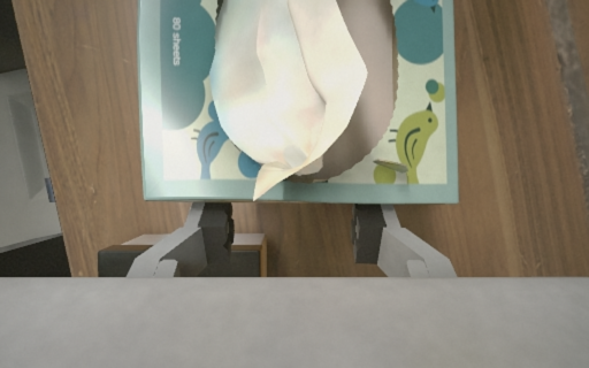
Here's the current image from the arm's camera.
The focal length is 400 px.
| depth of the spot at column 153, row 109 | 14 centimetres |
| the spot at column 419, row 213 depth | 36 centimetres |
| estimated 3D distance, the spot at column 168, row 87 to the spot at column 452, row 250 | 30 centimetres |
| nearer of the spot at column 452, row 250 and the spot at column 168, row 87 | the spot at column 168, row 87 |
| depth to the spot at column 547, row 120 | 36 centimetres |
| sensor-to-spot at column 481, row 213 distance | 36 centimetres |
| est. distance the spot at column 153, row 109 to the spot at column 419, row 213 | 28 centimetres |
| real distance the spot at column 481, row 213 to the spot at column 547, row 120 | 10 centimetres |
